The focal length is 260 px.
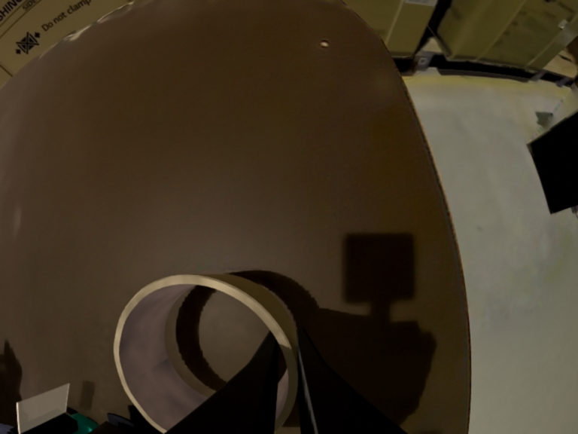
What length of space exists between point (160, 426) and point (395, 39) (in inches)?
43.95

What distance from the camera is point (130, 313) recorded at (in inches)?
3.75

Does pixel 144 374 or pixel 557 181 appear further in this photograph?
pixel 557 181

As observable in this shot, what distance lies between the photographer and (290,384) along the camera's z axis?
88 mm

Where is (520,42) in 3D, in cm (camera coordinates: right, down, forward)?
(109.8, -82.6, 69.0)

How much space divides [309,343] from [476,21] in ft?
3.987

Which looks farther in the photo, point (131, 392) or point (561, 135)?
point (561, 135)

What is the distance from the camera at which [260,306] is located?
0.312 ft

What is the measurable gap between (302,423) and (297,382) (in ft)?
0.056

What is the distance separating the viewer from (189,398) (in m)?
0.118

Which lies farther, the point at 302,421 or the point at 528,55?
the point at 528,55

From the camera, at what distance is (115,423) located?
11.5 centimetres

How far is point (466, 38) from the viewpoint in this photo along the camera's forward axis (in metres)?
0.740

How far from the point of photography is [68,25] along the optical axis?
0.396 metres

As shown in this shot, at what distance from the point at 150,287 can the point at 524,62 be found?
1767 millimetres

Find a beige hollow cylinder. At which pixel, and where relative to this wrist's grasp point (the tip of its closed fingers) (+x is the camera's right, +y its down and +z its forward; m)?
(146, 383), offset (-0.072, 0.030, -0.010)

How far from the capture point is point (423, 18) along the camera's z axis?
658 millimetres

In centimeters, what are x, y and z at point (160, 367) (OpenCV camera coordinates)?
(-7.3, 8.6, 12.0)
